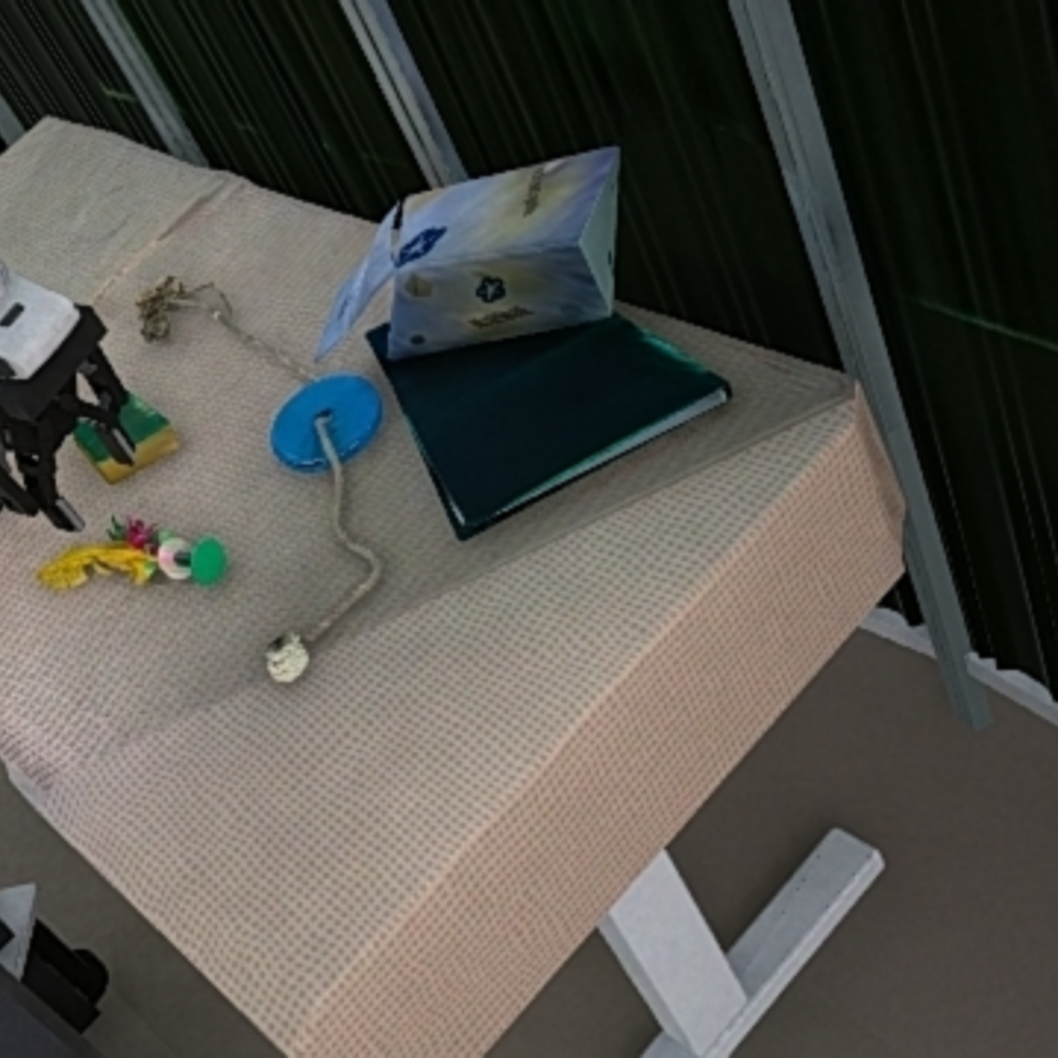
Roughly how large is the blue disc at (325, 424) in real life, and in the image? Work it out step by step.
True span: about 10.4 cm
Endpoints: (285, 465), (368, 382)
Span in pixels = sqrt((368 - 285)^2 + (465 - 382)^2) = 117 px
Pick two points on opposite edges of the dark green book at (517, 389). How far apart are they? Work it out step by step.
True span: about 20.6 cm
Endpoints: (414, 436), (646, 331)
Span in pixels = sqrt((646 - 414)^2 + (436 - 331)^2) = 255 px
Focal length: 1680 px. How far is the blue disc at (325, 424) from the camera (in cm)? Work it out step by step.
Depth = focal length * true span / span in pixels = 1680 * 10.4 / 117 = 149.3 cm
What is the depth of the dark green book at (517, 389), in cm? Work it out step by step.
Depth = focal length * true span / span in pixels = 1680 * 20.6 / 255 = 135.7 cm
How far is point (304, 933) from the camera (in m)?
1.123
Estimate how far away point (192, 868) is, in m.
1.204
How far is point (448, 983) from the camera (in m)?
1.148
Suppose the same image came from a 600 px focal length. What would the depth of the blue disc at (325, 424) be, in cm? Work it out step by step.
Depth = focal length * true span / span in pixels = 600 * 10.4 / 117 = 53.3 cm
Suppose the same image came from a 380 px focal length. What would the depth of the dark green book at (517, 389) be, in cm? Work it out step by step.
Depth = focal length * true span / span in pixels = 380 * 20.6 / 255 = 30.7 cm
